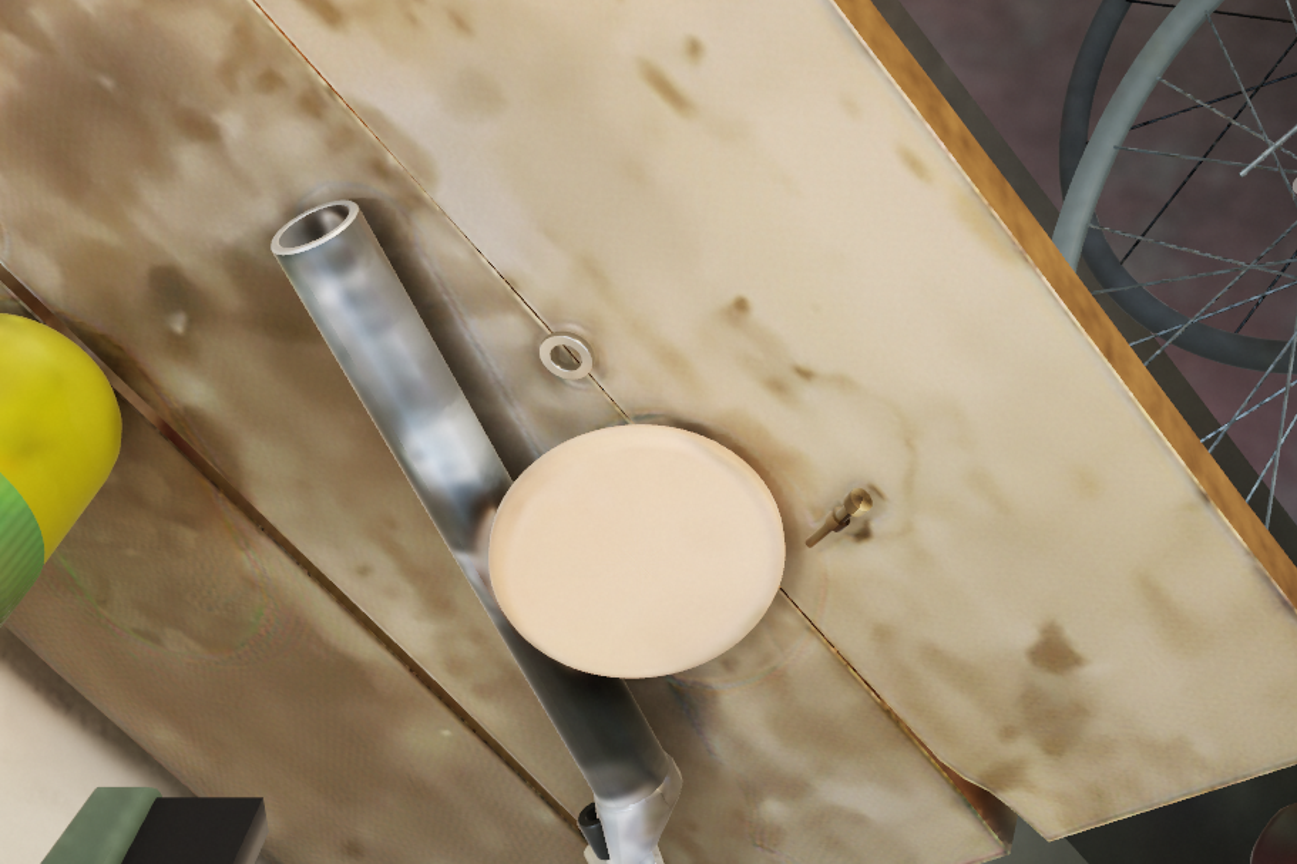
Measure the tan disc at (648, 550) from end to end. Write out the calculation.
True size ≈ 8.8 cm
Opposite edges: (488, 550), (784, 550)
Size in the image = 784 - 488 = 296 px
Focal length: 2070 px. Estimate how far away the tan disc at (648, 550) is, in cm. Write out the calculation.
Depth = focal length * true size / size in the image = 2070 * 8.8 / 296 = 61.5 cm
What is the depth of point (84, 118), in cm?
59.5
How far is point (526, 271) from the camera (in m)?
0.60
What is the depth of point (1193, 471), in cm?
59.7
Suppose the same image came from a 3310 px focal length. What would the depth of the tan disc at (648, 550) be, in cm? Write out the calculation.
Depth = focal length * true size / size in the image = 3310 * 8.8 / 296 = 98.4 cm
